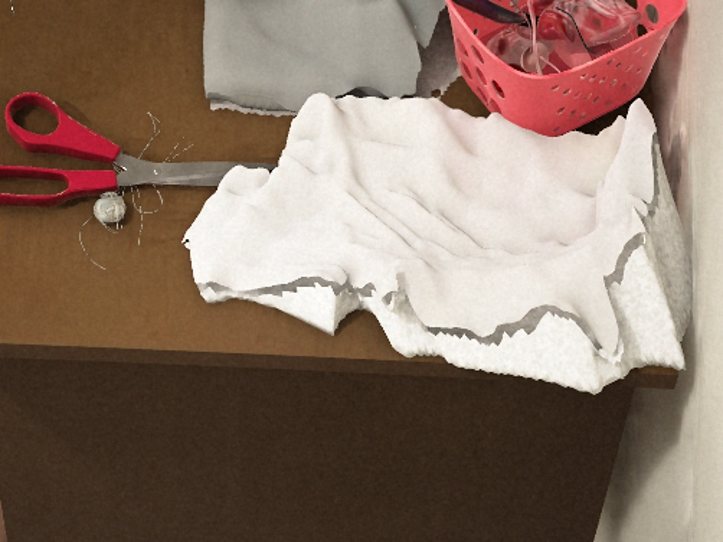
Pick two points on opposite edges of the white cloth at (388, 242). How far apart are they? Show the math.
Actual size ≈ 32.0 cm
Endpoints: (182, 240), (689, 247)
Apparent size = sqrt((689 - 182)^2 + (247 - 240)^2) = 507 px
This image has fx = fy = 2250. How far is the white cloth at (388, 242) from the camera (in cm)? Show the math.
Depth = focal length * actual size / apparent size = 2250 * 32.0 / 507 = 142.0 cm
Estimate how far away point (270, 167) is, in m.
1.48
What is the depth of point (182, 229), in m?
1.45
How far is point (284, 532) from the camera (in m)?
1.66
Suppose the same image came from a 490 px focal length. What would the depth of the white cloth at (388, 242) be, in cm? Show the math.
Depth = focal length * actual size / apparent size = 490 * 32.0 / 507 = 30.9 cm
